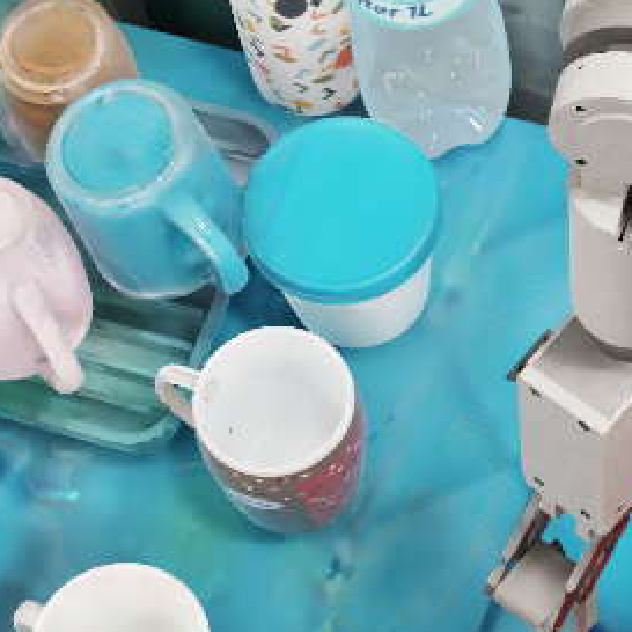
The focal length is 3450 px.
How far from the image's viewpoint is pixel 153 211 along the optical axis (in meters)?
1.70

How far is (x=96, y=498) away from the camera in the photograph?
5.914ft

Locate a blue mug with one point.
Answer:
(147, 211)

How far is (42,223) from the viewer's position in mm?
1713

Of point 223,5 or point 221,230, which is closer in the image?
point 221,230

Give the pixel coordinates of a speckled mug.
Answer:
(278,441)

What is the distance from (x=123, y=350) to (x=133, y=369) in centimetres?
2.4

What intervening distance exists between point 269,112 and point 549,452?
2.054 ft

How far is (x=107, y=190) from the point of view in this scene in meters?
1.70

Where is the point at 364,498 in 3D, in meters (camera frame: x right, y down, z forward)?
(0.025, 0.095, 1.783)

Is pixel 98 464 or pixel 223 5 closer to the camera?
pixel 98 464

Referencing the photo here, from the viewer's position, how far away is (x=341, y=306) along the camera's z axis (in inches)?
69.30

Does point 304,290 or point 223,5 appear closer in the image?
point 304,290

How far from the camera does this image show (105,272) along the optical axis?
176.4cm

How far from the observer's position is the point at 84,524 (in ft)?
5.89

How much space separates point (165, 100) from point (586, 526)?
456 millimetres

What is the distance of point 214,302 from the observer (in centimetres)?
181.1

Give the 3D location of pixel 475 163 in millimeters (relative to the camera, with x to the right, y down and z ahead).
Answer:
(86, -82, 1865)

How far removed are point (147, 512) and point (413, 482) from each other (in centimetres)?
14.0
